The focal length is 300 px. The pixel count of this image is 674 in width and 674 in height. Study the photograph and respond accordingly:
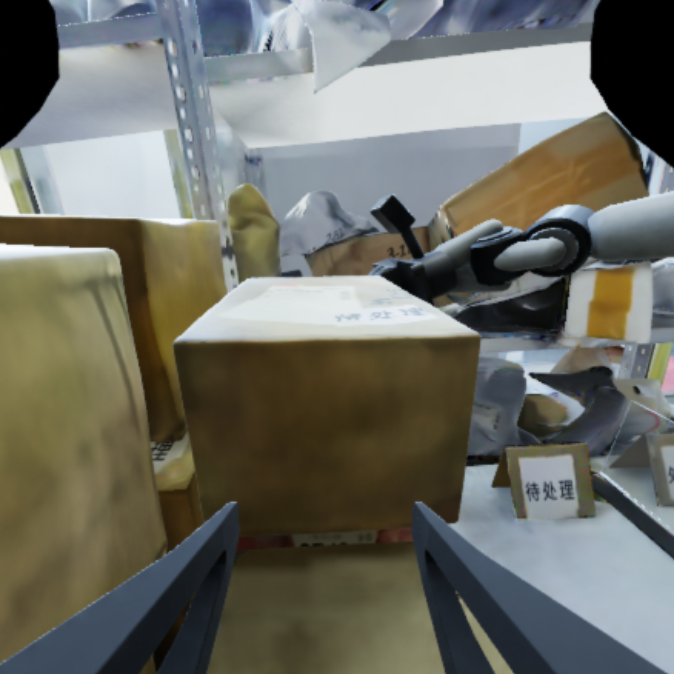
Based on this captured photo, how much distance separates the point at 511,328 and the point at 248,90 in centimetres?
54.1

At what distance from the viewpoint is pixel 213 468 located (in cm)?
14.7

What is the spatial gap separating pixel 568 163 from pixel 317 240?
0.361m

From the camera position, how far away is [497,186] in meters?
0.416

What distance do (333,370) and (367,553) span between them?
0.122 metres

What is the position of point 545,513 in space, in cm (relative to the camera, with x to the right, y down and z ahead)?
(27.1, 22.8, 42.1)

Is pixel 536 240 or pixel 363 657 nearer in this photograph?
pixel 363 657

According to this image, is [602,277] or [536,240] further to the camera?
[602,277]

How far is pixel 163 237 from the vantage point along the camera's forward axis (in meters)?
0.174

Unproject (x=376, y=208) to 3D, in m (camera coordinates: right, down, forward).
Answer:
(0.043, -0.151, 0.347)

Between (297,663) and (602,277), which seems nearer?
(297,663)

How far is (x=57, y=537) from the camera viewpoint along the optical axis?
0.301ft

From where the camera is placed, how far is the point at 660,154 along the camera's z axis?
1.2cm

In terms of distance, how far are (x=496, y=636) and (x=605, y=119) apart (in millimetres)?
577

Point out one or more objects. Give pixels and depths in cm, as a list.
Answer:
- brown cardboard parcel [268, 402]: 13.9 cm
- grey metal shelf rack [508, 71]: 45.4 cm
- white package [627, 311]: 46.0 cm
- pending label card [542, 480]: 42.3 cm

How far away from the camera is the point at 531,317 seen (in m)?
0.523

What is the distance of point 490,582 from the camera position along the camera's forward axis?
0.231 feet

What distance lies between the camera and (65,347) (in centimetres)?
9.7
